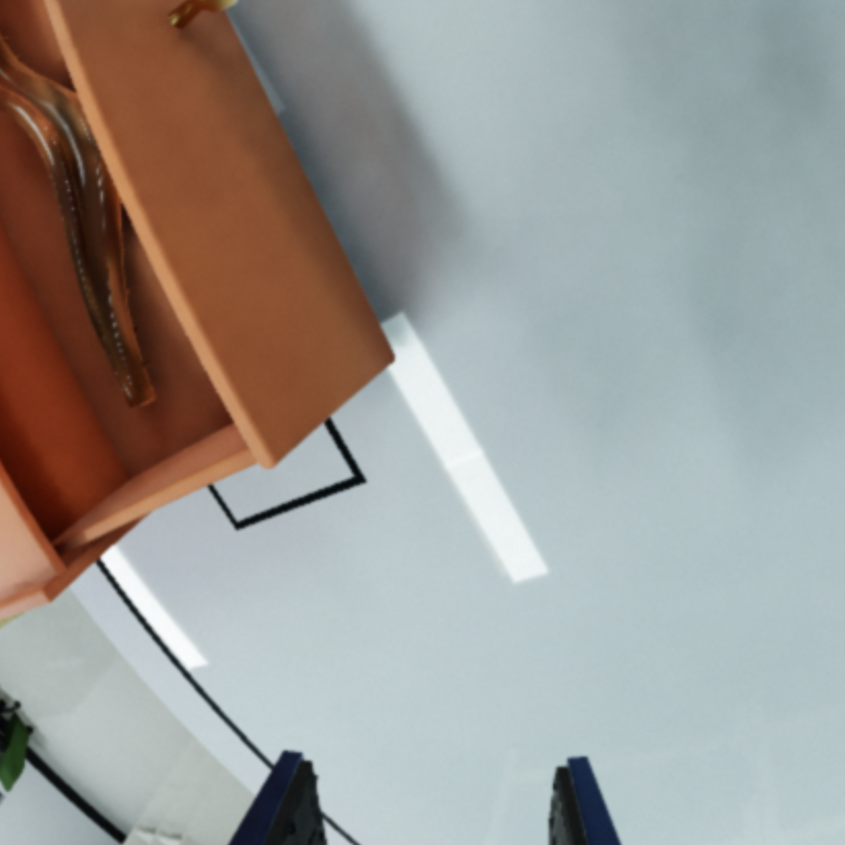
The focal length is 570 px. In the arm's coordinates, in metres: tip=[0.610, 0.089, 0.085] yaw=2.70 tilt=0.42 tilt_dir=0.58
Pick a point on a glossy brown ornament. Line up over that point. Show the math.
Glossy brown ornament: pixel (68, 151)
Where the gripper would land: (524, 520)
Error right in the image ~ -0.140 m
Error up in the image ~ 0.128 m
Image right, in the arm's axes = (cos(yaw), sin(yaw)) = (cos(2.70), sin(2.70)) = (-0.904, 0.427)
Image up, in the arm's axes = (-sin(yaw), cos(yaw)) = (-0.427, -0.904)
Move = error right * image right + error up * image up = -0.140 * (-0.904, 0.427) + 0.128 * (-0.427, -0.904) = (0.072, -0.175) m
Target = tip + move = (0.610, 0.089) + (0.072, -0.175) = (0.682, -0.086) m
Distance to move = sqrt(0.072**2 + (-0.175)**2) = 0.189 m
Lined up before the move (within 0.02 m)? 0.189 >= 0.02, so no
